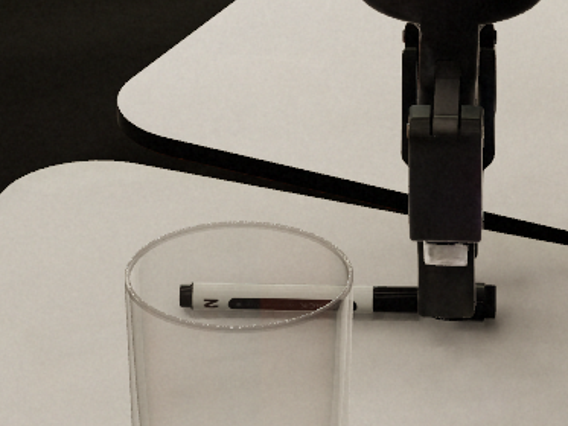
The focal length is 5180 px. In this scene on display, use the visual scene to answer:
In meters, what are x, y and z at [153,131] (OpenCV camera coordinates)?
(-0.054, -0.034, 2.139)

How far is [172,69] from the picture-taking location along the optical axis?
219.1cm

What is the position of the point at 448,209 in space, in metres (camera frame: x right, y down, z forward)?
(0.061, -0.001, 1.911)

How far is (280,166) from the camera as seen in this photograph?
2113 millimetres

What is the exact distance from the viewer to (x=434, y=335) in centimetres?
198.3

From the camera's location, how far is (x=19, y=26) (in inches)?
145.72

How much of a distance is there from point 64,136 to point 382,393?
1.62 metres

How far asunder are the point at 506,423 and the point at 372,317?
97mm

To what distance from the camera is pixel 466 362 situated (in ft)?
6.44

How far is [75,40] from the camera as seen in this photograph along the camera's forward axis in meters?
3.68

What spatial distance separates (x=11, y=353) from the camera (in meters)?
1.97

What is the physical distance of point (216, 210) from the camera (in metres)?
2.08

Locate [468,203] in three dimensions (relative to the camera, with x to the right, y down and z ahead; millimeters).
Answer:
(68, -4, 1908)

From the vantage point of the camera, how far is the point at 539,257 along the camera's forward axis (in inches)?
80.29
